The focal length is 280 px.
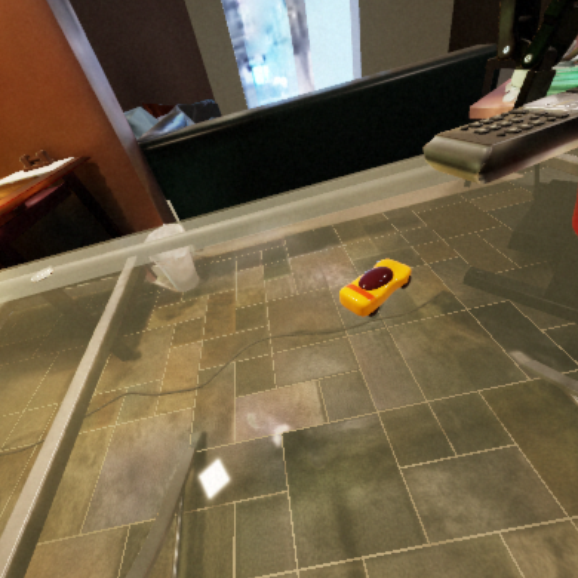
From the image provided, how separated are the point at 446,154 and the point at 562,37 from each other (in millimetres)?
112

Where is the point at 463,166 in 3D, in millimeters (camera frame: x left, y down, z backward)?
(-113, -79, -177)

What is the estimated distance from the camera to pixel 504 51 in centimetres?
20.1

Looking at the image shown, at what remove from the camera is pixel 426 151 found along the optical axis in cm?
19.7

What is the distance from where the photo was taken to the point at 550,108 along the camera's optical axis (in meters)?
0.185

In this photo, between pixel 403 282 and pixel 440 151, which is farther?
pixel 403 282

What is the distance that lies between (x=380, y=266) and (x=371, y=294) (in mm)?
39

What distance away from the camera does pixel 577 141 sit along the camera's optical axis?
0.613 ft

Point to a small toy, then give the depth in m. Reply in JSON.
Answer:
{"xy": [368, 295], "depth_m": 0.230}

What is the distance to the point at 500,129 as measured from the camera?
179 millimetres

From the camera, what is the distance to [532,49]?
188 millimetres

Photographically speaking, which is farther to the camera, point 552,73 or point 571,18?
point 552,73

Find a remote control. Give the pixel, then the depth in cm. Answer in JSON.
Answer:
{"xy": [515, 134], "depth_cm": 16.9}

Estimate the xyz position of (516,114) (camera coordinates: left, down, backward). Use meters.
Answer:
(-0.160, -0.122, -0.190)

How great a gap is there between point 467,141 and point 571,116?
6.9cm

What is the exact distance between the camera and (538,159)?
184mm

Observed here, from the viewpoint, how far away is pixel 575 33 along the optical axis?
0.599 feet

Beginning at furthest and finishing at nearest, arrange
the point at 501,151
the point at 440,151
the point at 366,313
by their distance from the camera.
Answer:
1. the point at 366,313
2. the point at 440,151
3. the point at 501,151

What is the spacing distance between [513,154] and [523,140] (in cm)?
1.2
